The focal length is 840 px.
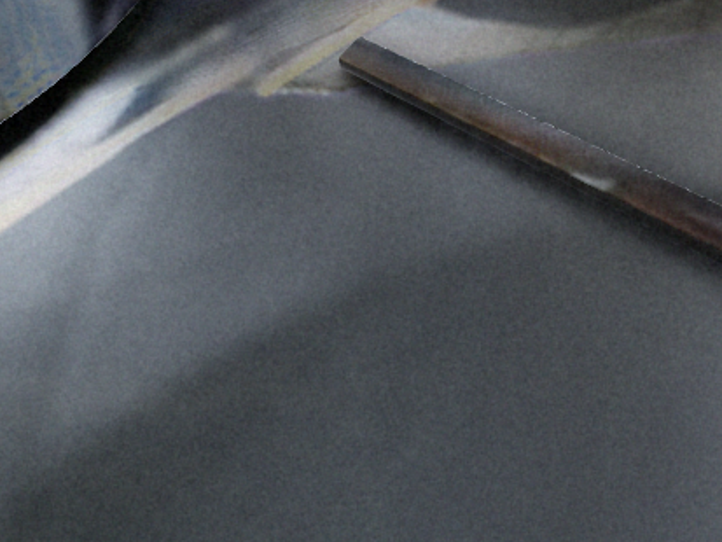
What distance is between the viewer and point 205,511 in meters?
0.267

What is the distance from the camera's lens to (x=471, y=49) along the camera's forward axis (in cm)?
33.6

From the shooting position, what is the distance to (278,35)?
0.360 metres

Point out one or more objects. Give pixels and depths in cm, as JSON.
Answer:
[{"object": "long thin stick", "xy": [707, 231], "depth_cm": 27.3}]

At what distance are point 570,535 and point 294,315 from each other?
0.354 feet

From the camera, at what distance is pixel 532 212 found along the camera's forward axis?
29.6 centimetres

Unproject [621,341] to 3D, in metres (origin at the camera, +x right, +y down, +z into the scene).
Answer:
(0.077, 0.020, 0.270)

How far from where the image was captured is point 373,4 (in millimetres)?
359

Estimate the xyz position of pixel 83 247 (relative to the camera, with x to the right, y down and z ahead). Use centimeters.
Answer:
(-11.0, -1.0, 32.4)

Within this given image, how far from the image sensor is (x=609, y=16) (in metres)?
0.331

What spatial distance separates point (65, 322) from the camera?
309 millimetres

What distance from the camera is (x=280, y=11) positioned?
36.8 centimetres

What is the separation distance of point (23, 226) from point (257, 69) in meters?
0.118
